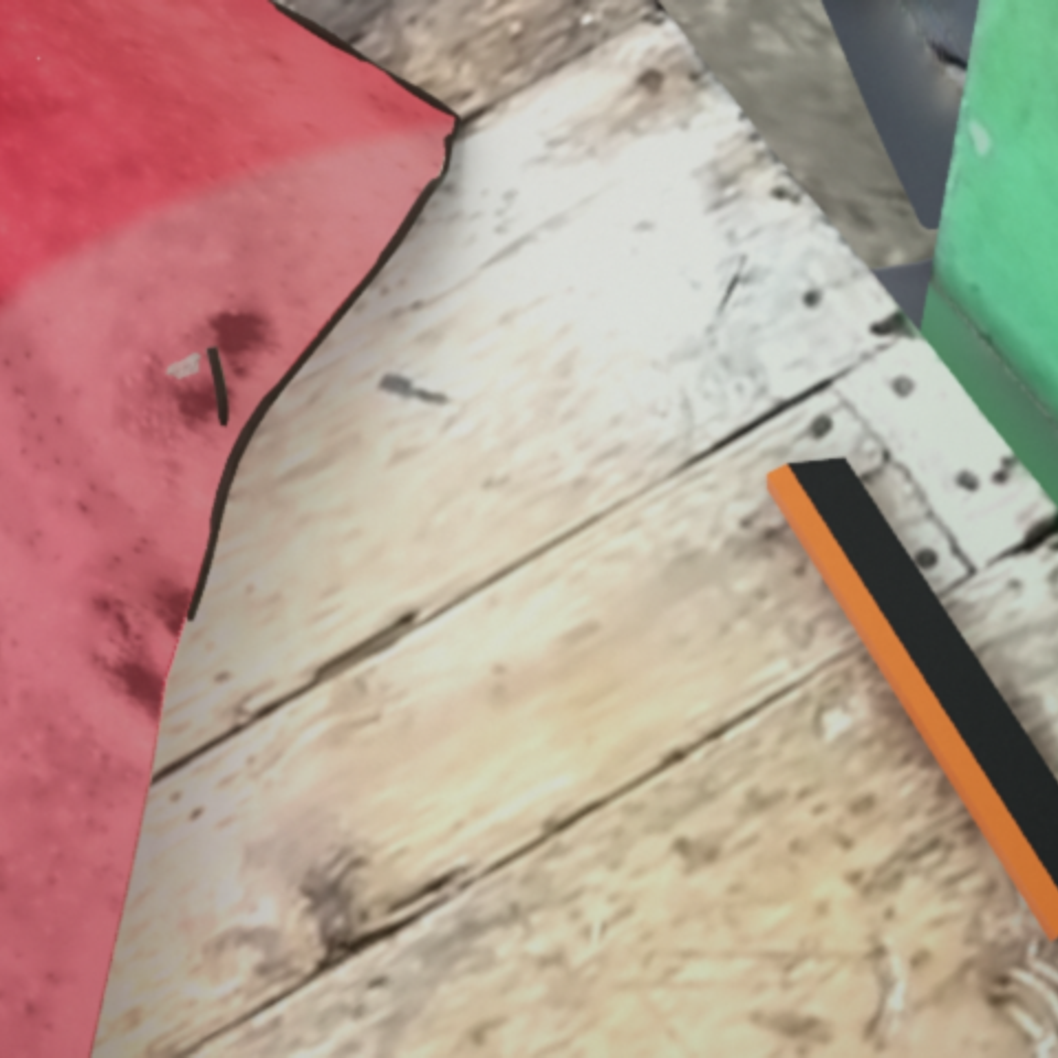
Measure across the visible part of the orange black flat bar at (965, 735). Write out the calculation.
Real size: about 2.1 cm
Edges: (934, 755), (1009, 708)
Size in pixels = sqrt((1009 - 934)^2 + (755 - 708)^2) = 89 px
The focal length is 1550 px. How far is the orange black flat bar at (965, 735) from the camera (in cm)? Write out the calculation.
Depth = focal length * real size / size in pixels = 1550 * 2.1 / 89 = 36.6 cm
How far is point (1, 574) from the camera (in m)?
0.37
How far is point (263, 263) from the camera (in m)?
0.41
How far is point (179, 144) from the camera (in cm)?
41.6
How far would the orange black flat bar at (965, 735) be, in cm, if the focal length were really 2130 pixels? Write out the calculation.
Depth = focal length * real size / size in pixels = 2130 * 2.1 / 89 = 50.3 cm
